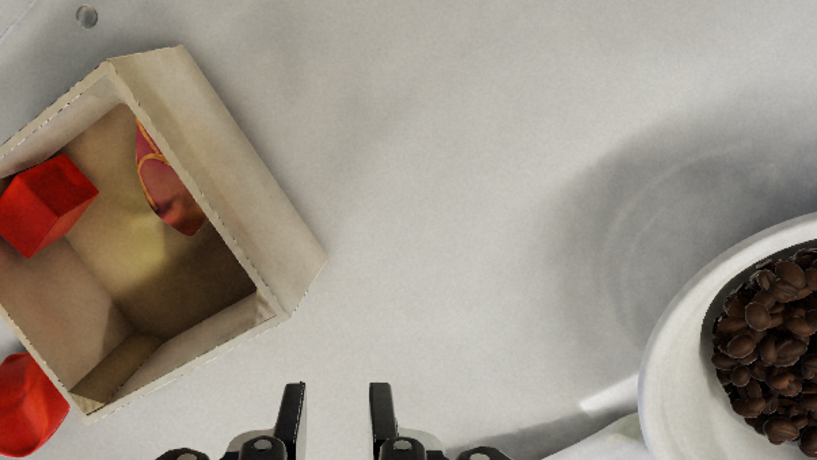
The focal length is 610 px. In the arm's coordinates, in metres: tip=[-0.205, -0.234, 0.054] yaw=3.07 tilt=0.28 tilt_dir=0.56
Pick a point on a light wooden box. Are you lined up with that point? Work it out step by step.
Light wooden box: at (79, 316)
Where the gripper would land: (395, 267)
Offset right in the picture ~ -0.166 m
Offset up in the picture ~ -0.033 m
Picture right, in the arm's axes = (cos(yaw), sin(yaw)) = (cos(3.07), sin(3.07)) = (-0.997, 0.072)
Picture up, in the arm's axes = (-sin(yaw), cos(yaw)) = (-0.072, -0.997)
Move = offset right * picture right + offset up * picture up = -0.166 * (-0.997, 0.072) + (-0.033) * (-0.072, -0.997) = (0.168, 0.021) m
Goal = tip + move = (-0.205, -0.234) + (0.168, 0.021) = (-0.037, -0.213) m
Distance to move = sqrt(0.168**2 + 0.021**2) = 0.169 m
Lined up (within 0.02 m)? 0.169 >= 0.02, so no
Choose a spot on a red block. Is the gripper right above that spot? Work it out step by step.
Red block: at (26, 223)
Where the gripper would land: (395, 267)
Offset right in the picture ~ -0.179 m
Offset up in the picture ~ 0.024 m
Picture right, in the arm's axes = (cos(yaw), sin(yaw)) = (cos(3.07), sin(3.07)) = (-0.997, 0.072)
Picture up, in the arm's axes = (-sin(yaw), cos(yaw)) = (-0.072, -0.997)
Move = offset right * picture right + offset up * picture up = -0.179 * (-0.997, 0.072) + 0.024 * (-0.072, -0.997) = (0.177, -0.037) m
Goal = tip + move = (-0.205, -0.234) + (0.177, -0.037) = (-0.028, -0.271) m
Distance to move = sqrt(0.177**2 + (-0.037)**2) = 0.181 m
Lined up (within 0.02 m)? 0.181 >= 0.02, so no
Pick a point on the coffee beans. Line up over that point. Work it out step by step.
Coffee beans: at (810, 451)
Where the gripper would land: (395, 267)
Offset right in the picture ~ 0.186 m
Offset up in the picture ~ -0.054 m
Picture right, in the arm's axes = (cos(yaw), sin(yaw)) = (cos(3.07), sin(3.07)) = (-0.997, 0.072)
Picture up, in the arm's axes = (-sin(yaw), cos(yaw)) = (-0.072, -0.997)
Move = offset right * picture right + offset up * picture up = 0.186 * (-0.997, 0.072) + (-0.054) * (-0.072, -0.997) = (-0.182, 0.067) m
Goal = tip + move = (-0.205, -0.234) + (-0.182, 0.067) = (-0.387, -0.167) m
Distance to move = sqrt((-0.182)**2 + 0.067**2) = 0.194 m
Lined up before moving (within 0.02 m)? 0.194 >= 0.02, so no
